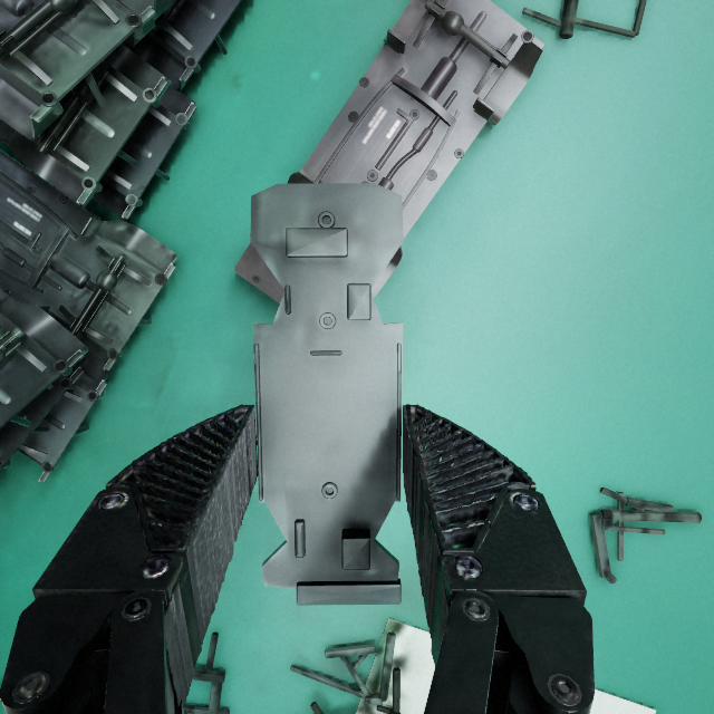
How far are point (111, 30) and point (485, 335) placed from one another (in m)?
0.241

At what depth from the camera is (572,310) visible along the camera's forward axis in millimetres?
303

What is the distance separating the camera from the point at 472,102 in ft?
0.876

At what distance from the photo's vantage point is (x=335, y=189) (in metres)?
0.149

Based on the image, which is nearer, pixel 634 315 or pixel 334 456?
pixel 334 456

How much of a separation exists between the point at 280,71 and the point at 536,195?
166 millimetres

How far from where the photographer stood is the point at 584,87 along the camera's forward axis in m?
0.289

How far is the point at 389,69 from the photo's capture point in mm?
266

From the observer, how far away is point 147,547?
10.0 centimetres

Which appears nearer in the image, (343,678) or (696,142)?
(696,142)

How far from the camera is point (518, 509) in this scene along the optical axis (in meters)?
0.108

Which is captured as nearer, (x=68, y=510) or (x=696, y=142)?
(x=696, y=142)

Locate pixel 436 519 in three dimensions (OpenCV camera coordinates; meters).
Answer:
(0.017, 0.034, 0.103)

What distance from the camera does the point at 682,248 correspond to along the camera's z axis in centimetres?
29.9

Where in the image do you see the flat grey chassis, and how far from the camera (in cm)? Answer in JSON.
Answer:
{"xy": [320, 350], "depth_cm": 15.4}

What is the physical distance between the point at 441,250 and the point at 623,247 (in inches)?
4.29

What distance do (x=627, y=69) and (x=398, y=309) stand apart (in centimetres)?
19.0

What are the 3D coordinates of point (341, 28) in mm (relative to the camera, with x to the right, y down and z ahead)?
(-9, -188, 285)
